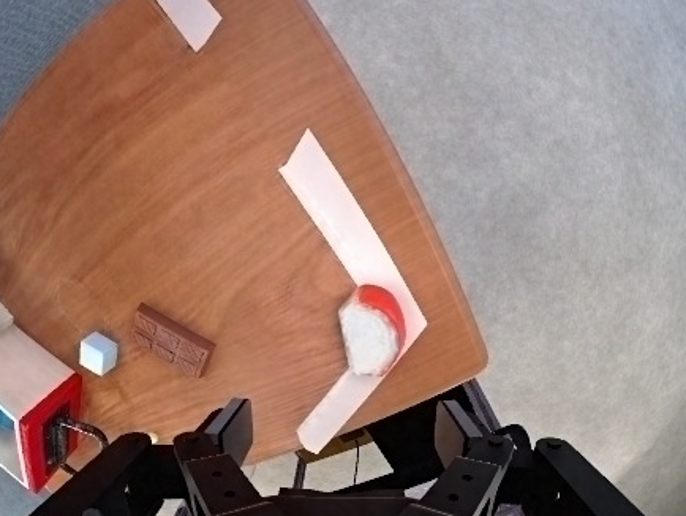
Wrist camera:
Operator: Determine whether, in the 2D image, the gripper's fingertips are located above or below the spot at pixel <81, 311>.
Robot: Below
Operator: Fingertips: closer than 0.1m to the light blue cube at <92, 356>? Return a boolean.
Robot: False
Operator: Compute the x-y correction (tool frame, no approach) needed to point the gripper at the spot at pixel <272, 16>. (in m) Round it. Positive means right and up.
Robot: (-0.05, 0.23)
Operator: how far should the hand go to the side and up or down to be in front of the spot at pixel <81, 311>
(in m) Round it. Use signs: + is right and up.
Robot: (-0.22, 0.03)
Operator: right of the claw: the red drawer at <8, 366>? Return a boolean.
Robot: False
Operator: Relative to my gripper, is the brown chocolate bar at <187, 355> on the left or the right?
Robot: left
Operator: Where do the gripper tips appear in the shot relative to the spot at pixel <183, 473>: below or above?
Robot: Above
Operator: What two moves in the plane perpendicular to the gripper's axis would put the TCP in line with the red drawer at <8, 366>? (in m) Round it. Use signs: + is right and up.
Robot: (-0.30, -0.02)
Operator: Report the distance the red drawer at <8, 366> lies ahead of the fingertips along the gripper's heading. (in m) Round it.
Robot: 0.07
